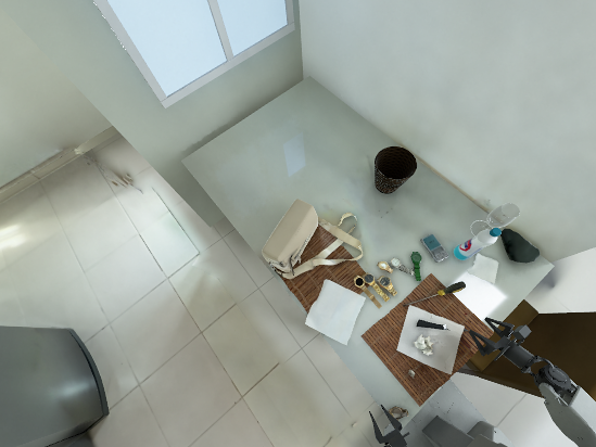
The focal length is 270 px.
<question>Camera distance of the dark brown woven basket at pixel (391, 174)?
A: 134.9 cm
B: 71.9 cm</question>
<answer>A</answer>
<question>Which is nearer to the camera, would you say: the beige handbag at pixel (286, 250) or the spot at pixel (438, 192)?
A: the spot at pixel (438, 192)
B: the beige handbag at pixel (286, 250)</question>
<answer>B</answer>
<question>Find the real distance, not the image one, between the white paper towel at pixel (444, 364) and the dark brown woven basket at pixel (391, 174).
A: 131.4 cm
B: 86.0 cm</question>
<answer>B</answer>
